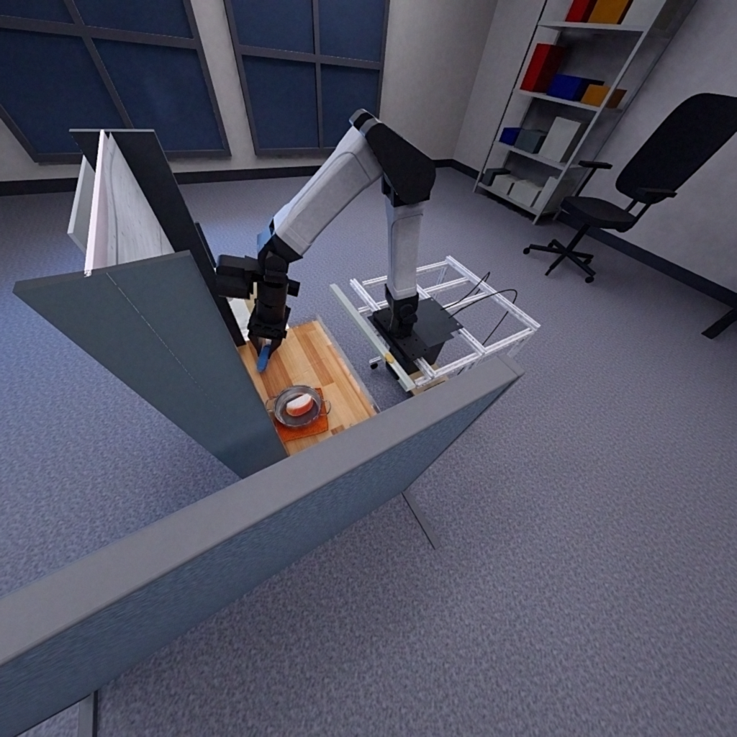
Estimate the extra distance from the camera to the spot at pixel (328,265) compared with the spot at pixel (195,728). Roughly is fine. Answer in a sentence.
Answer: The spot at pixel (328,265) is more remote from the camera than the spot at pixel (195,728) by 133 cm.
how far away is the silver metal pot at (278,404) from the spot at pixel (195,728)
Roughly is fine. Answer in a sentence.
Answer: The direct distance between the spot at pixel (195,728) and the silver metal pot at (278,404) works out to 90 cm.
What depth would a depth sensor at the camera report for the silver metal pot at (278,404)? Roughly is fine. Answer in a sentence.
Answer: Looking through the camera, the silver metal pot at (278,404) is about 53 cm away.
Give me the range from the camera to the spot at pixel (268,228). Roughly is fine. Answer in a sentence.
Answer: The spot at pixel (268,228) has a depth from the camera of 42 cm.
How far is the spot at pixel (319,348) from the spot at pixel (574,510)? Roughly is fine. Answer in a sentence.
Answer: The straight-line distance between the spot at pixel (319,348) and the spot at pixel (574,510) is 126 cm.
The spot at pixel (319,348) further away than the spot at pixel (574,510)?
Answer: no
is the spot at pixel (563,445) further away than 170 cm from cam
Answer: no
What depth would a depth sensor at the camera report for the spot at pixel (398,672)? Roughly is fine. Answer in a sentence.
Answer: Looking through the camera, the spot at pixel (398,672) is about 73 cm away.
